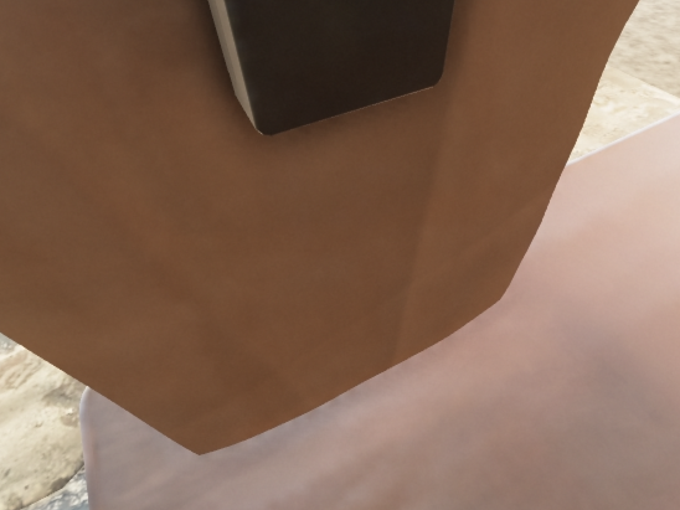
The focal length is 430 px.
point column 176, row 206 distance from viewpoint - 0.05 m
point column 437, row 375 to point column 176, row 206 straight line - 0.13 m
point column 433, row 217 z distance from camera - 0.08 m
